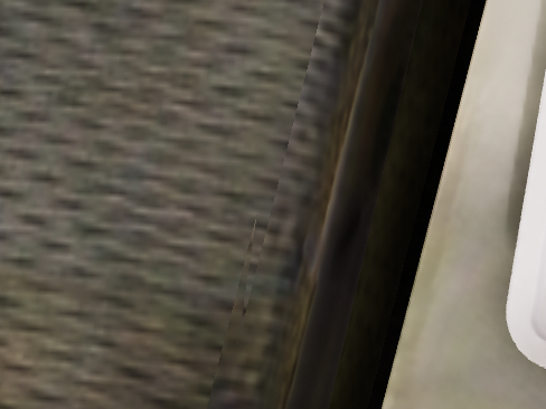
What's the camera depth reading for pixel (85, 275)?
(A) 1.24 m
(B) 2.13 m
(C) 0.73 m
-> (A)
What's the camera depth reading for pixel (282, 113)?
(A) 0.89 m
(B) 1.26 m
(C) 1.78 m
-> (B)
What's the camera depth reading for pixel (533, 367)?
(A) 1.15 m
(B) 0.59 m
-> (A)
